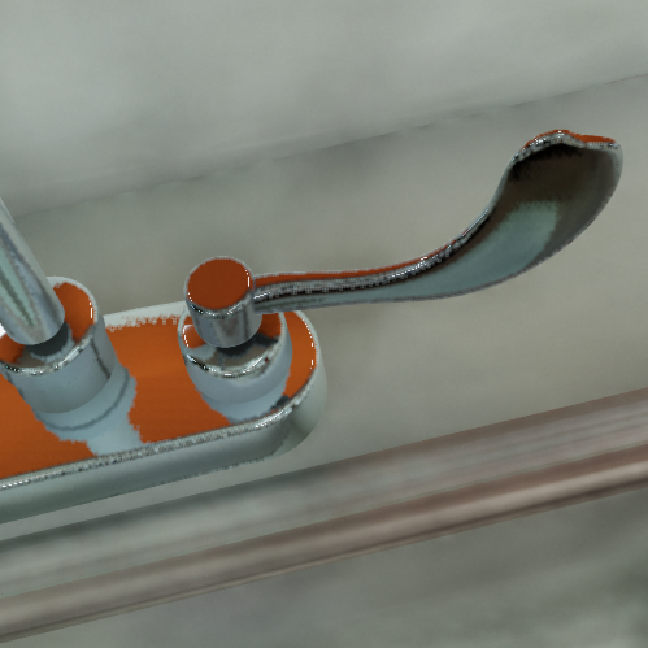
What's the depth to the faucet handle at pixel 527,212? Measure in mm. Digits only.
250
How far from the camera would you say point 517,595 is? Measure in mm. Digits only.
369
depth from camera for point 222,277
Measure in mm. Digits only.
270
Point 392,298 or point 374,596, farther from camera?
point 374,596
